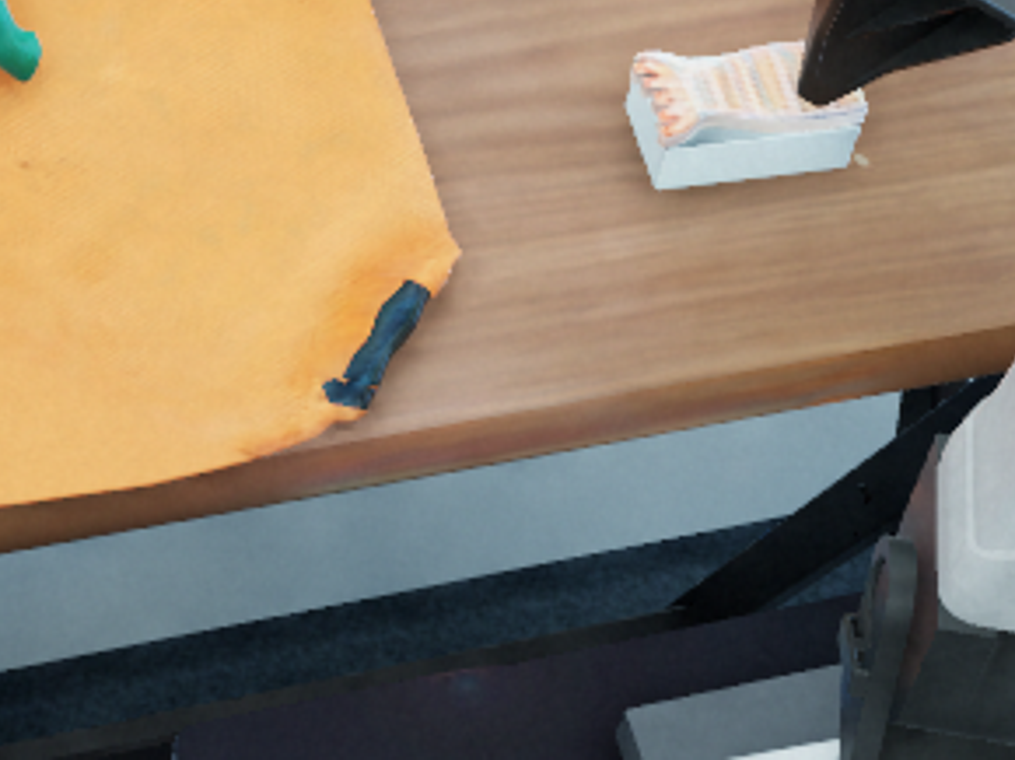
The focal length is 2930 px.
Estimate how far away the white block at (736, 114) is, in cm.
94.3
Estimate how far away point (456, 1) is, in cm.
99.8
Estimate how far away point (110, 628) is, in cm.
162.7
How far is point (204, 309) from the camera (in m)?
0.902
